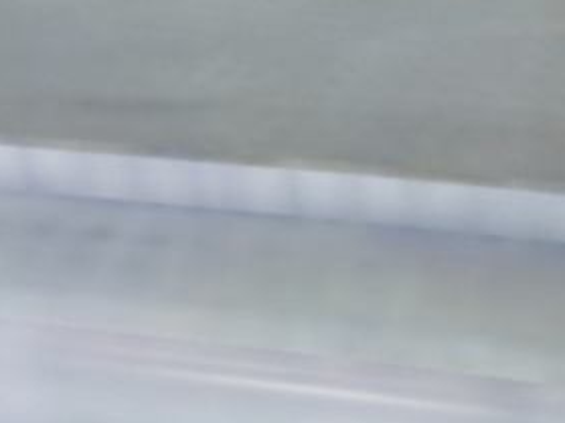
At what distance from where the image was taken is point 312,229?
0.413 ft

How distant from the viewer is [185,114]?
7.88 inches

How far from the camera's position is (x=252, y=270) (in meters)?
0.121

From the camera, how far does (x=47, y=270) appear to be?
0.122 metres

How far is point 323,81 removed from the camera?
8.30 inches

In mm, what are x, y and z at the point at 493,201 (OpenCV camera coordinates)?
(20, -1, 123)

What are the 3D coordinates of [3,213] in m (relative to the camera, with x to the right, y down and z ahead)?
(-0.029, 0.000, 0.130)

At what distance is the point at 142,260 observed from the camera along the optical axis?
0.123 meters

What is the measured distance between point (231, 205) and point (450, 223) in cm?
2.2

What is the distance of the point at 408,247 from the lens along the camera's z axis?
0.123 metres

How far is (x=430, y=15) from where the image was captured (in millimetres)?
239

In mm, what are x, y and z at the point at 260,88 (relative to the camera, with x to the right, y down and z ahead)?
(-4, -20, 209)

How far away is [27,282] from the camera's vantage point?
4.74 inches
